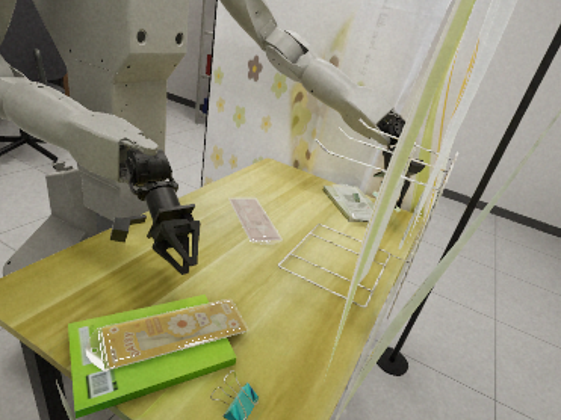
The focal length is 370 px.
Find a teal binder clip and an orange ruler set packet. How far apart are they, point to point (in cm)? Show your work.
Teal binder clip: pixel (239, 416), depth ~ 50.6 cm
Orange ruler set packet: pixel (159, 340), depth ~ 56.9 cm
Difference in the image plane ~ 15.6 cm
Depth difference = 56.9 - 50.6 = 6.3 cm
Total distance = sqrt(difference in the image plane**2 + depth difference**2) = sqrt(15.6**2 + 6.3**2) = 16.8 cm
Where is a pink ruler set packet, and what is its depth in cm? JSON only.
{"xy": [263, 233], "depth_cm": 92.4}
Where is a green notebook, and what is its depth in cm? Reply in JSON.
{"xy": [177, 370], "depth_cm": 53.9}
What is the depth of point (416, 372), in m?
1.62
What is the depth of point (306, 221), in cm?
103.6
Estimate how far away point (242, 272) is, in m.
0.79
